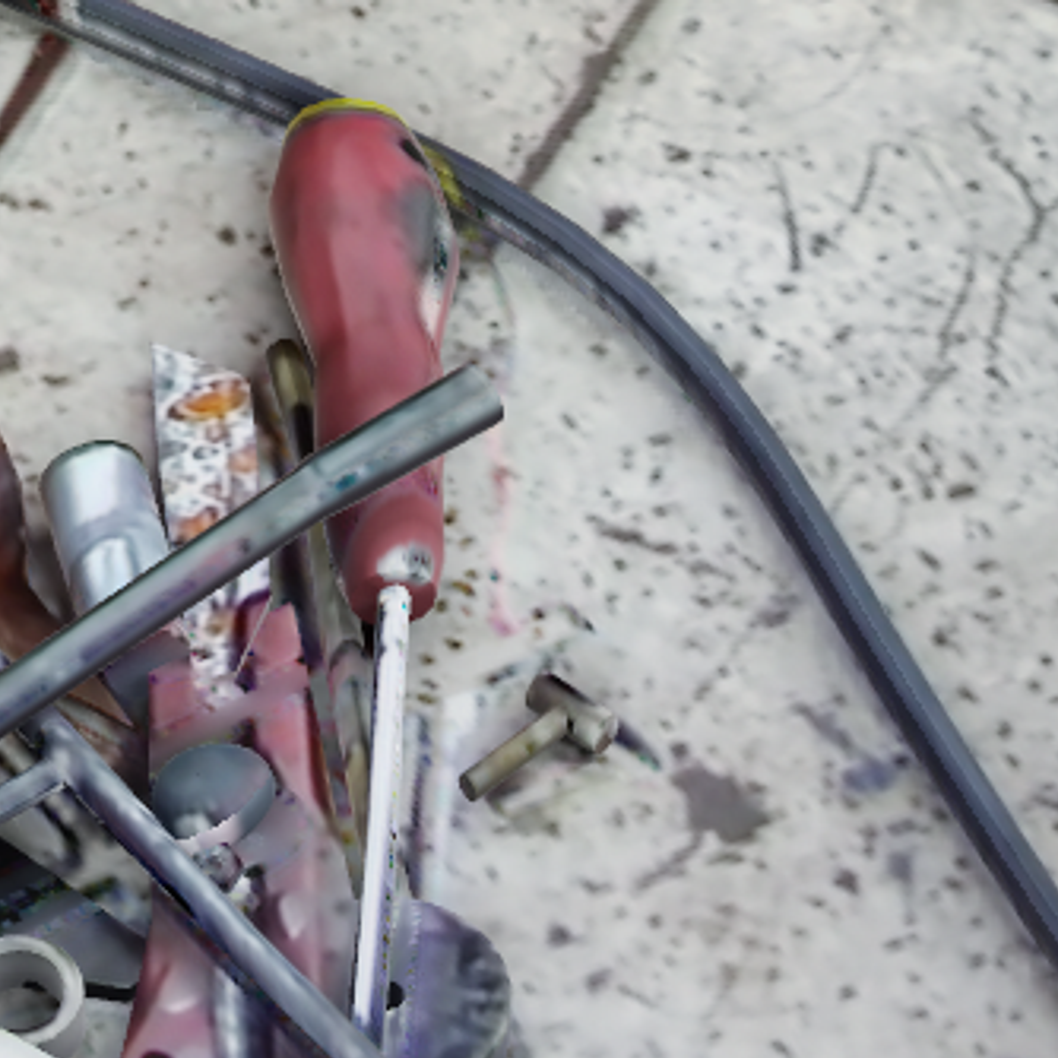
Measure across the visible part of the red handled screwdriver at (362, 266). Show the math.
Actual size ≈ 3.2 cm
Endpoints: (281, 283), (456, 247)
Size in the image = √((456 - 281)² + (283 - 247)²) = 179 px
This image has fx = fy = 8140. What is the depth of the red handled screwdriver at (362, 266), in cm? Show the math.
Distance from the camera = focal length · actual size / size in the image = 8140 · 3.2 / 179 = 145.5 cm
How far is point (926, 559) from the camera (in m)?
1.42
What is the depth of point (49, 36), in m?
1.51
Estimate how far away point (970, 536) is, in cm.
142.2
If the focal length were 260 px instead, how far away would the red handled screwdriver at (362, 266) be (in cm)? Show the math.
Distance from the camera = focal length · actual size / size in the image = 260 · 3.2 / 179 = 4.6 cm
